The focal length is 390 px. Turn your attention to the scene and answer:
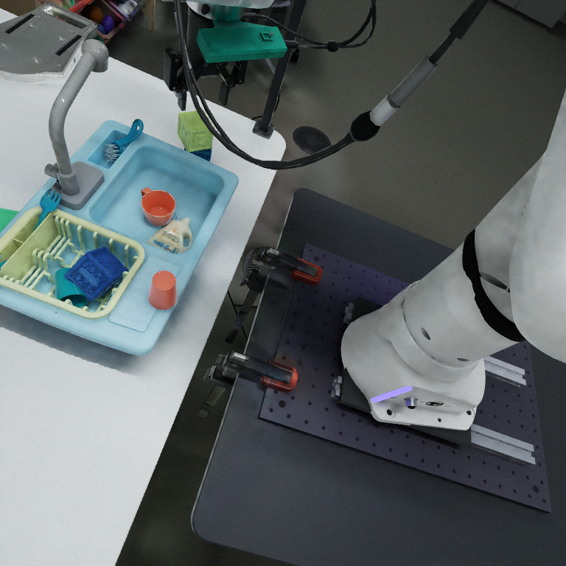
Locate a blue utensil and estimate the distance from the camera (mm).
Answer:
[116, 152], 691 mm

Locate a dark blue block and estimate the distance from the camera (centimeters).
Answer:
(88, 274), 55.6 centimeters

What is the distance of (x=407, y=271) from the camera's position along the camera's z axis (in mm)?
727

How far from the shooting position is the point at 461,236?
2.02m

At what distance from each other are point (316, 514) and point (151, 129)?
2.650ft

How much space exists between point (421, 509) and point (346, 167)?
1753mm

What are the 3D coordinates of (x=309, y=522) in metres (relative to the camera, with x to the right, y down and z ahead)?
(0.032, 0.293, 0.473)

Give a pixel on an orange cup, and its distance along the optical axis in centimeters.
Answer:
(162,284), 52.2 centimeters

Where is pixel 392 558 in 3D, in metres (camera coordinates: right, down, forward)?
(0.137, 0.344, 0.482)

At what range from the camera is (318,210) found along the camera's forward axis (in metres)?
0.73

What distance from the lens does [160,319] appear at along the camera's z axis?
55.5 centimetres

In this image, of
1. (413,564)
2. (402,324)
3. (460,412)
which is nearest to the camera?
(402,324)

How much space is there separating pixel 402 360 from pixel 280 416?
0.577 feet

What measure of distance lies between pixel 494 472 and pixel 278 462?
1.077 ft

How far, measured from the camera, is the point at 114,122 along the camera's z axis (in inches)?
27.97

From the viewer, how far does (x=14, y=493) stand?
1.615 ft

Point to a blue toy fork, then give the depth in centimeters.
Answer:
[50, 205], 57.5 centimeters

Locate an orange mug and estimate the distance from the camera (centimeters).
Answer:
(152,202), 70.5 centimeters

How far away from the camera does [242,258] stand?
1.55 meters

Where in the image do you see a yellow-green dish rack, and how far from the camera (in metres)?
[26,256], 0.556 metres

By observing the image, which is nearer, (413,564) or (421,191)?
(413,564)

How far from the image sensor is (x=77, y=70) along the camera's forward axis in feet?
1.63

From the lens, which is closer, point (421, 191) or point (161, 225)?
point (161, 225)
